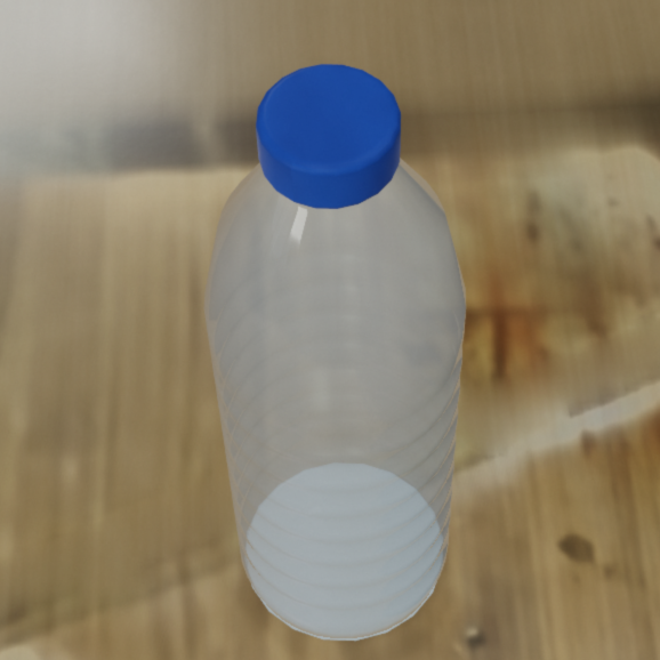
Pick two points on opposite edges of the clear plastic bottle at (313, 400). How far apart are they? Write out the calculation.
Real span ≈ 5.9 cm
Edges: (218, 404), (458, 396)
Span in pixels = √((458 − 218)² + (404 − 396)²) = 240 px
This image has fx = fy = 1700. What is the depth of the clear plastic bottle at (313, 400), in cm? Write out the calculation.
Depth = focal length × real span ÷ span in pixels = 1700 × 5.9 ÷ 240 = 41.8 cm
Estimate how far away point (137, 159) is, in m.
0.60
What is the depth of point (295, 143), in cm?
34.2
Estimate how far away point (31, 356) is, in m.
0.56
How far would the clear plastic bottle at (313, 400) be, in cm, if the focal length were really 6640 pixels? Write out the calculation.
Depth = focal length × real span ÷ span in pixels = 6640 × 5.9 ÷ 240 = 163.2 cm
